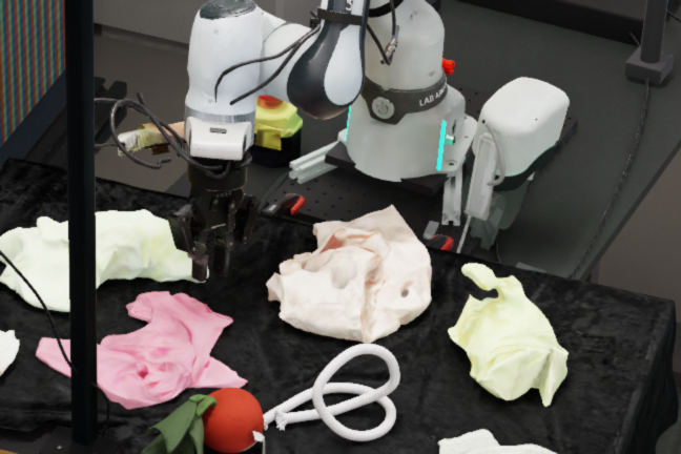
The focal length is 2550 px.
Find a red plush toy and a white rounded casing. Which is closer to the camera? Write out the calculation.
Red plush toy: at (229, 432), depth ≈ 295.7 cm
White rounded casing: at (528, 132), depth ≈ 341.9 cm
Comparison: 295.7 < 341.9
Answer: red plush toy
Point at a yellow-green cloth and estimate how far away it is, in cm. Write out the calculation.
Location: (509, 341)
Edge pixels: (470, 361), (539, 310)
Size in pixels = √((539 − 470)² + (361 − 310)²) = 86 px
Real size ≈ 10.7 cm
Depth = focal length × real size / size in pixels = 2550 × 10.7 / 86 = 317.3 cm
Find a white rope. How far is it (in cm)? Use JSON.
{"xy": [388, 421], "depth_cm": 305.0}
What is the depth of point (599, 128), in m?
3.86
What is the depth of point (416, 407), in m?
3.10
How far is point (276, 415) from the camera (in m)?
3.04
